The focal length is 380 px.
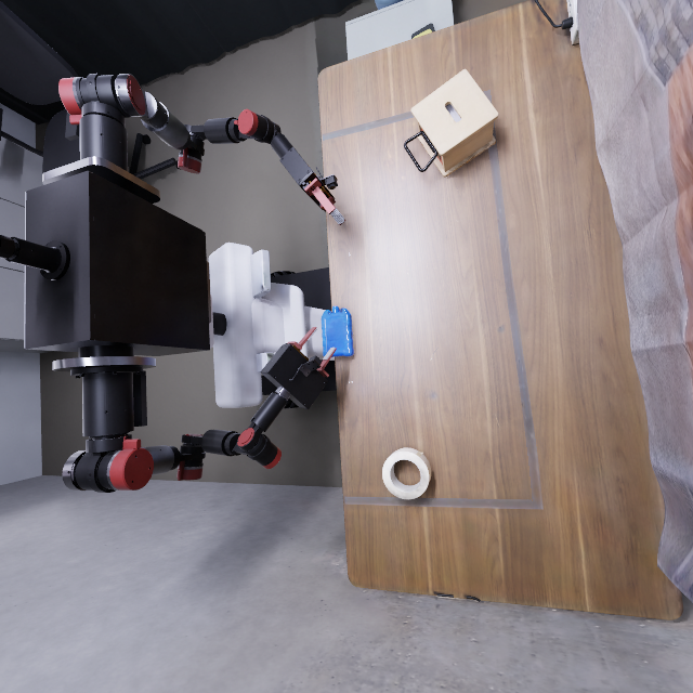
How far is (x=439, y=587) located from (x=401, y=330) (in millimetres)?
650

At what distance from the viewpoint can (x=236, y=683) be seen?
0.70m

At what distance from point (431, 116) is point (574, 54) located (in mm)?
385

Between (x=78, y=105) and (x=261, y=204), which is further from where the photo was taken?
(x=261, y=204)

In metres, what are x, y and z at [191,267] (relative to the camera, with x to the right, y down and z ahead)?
(-0.355, -0.180, 0.865)

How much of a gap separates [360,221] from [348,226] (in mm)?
37

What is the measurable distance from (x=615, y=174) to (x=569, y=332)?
34.2cm

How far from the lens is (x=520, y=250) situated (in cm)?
93.2

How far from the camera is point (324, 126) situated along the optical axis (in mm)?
1127

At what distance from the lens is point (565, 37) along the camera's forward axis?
3.053 feet

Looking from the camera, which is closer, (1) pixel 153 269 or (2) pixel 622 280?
(1) pixel 153 269

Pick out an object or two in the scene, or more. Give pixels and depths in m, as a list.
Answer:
- wooden drawer box [465,100]: 0.887 m
- blue ice pack [338,325]: 1.044 m

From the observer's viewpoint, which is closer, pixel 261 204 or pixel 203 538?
pixel 203 538

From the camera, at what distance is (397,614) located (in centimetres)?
88.1

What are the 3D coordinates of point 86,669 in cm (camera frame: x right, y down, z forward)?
(-52.3, 64.9, 75.9)

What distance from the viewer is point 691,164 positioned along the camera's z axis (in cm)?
53.9

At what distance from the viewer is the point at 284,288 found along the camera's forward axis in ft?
4.36

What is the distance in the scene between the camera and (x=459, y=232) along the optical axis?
3.219 feet
